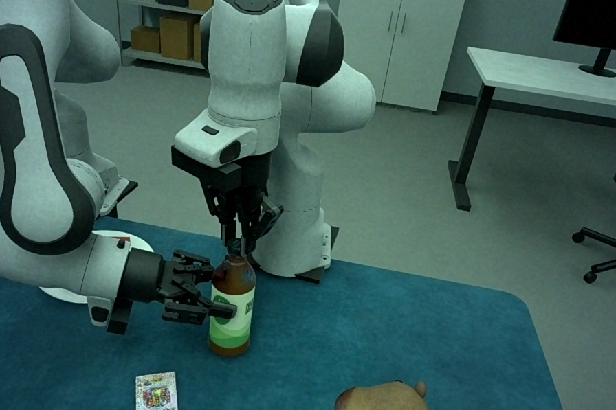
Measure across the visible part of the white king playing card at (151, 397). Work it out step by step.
Actual size ≈ 5.5 cm
Edges: (136, 399), (176, 396)
Size in pixels = √((176 - 136)² + (399 - 396)²) = 40 px
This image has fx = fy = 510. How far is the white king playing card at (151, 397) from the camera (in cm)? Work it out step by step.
Distance from the camera = focal length × actual size / size in pixels = 510 × 5.5 / 40 = 70.1 cm
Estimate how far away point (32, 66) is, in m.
0.56
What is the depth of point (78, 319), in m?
0.84
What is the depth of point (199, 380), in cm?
76.8
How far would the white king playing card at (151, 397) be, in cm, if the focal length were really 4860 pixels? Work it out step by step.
Distance from the camera = focal length × actual size / size in pixels = 4860 × 5.5 / 40 = 668.2 cm
